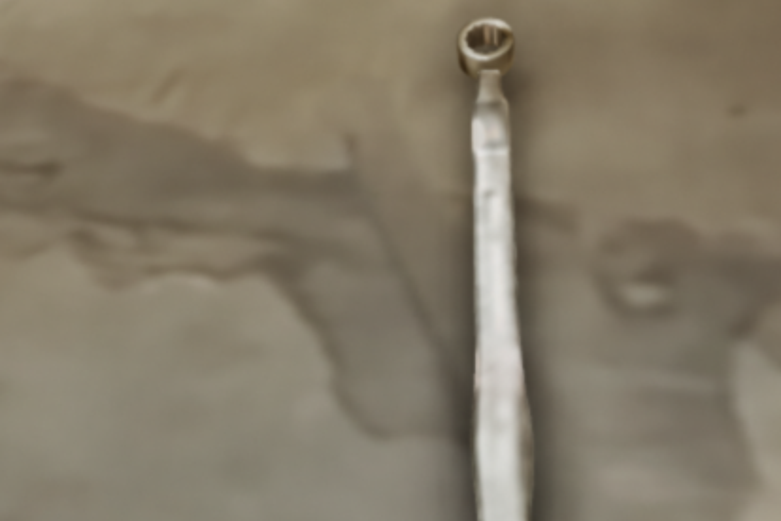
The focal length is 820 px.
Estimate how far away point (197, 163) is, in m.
0.19
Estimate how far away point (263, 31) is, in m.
0.21
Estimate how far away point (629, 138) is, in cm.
18.5
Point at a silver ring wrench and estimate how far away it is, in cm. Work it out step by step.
Position in the image: (504, 474)
Edge pixels: (469, 443), (533, 441)
Apparent span = sqrt((533 - 469)^2 + (443 - 441)^2) = 64 px
Real span ≈ 1.1 cm
Distance = focal length * real span / apparent span = 820 * 1.1 / 64 = 14.1 cm
